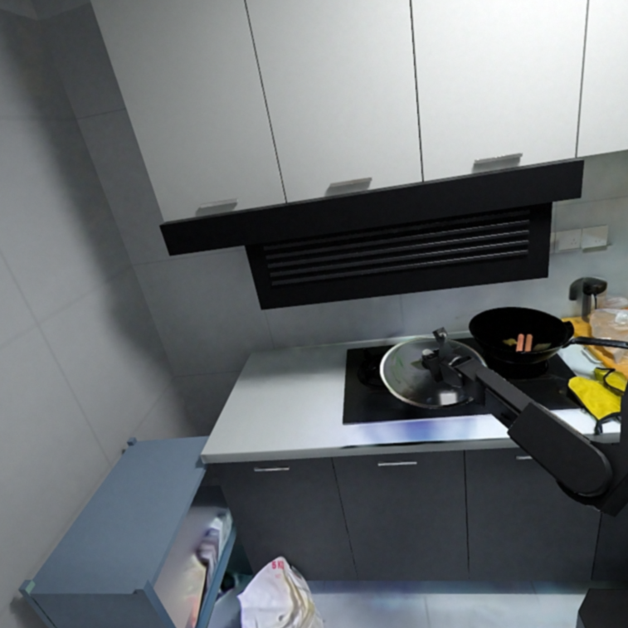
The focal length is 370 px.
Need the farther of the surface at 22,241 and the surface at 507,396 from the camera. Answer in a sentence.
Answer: The surface at 22,241 sits farther back.
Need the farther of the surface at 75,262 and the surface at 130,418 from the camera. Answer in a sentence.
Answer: The surface at 130,418 sits farther back.
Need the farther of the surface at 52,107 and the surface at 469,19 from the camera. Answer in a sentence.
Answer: The surface at 52,107 sits farther back.
